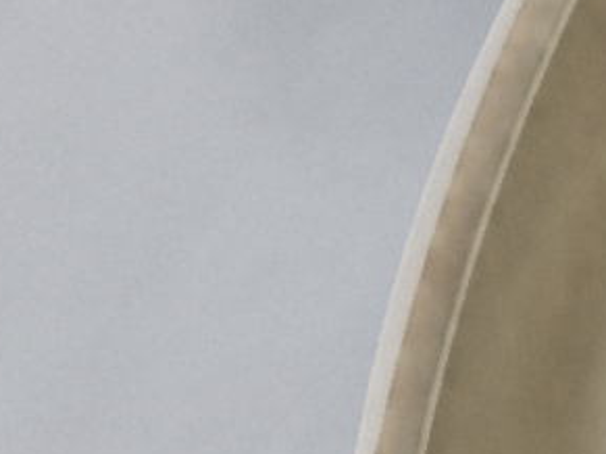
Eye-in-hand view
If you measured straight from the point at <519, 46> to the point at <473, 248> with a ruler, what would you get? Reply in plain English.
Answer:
That's roughly 1.0 cm.
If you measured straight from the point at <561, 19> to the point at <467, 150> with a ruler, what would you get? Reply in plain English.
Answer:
That's roughly 0.8 cm.
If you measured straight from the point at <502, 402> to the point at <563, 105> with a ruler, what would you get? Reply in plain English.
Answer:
That's roughly 2.2 cm.
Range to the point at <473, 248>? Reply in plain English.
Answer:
Depth: 9.1 cm.
